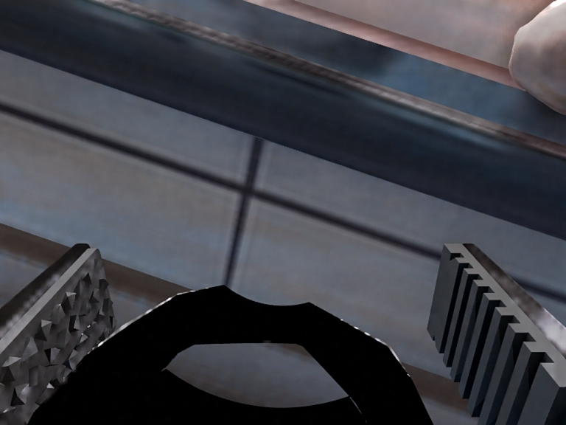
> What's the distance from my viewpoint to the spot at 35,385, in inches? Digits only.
2.4
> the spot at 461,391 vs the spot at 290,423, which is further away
spot at 461,391
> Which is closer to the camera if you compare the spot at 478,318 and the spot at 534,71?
spot at 478,318
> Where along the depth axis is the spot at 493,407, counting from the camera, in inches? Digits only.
2.5
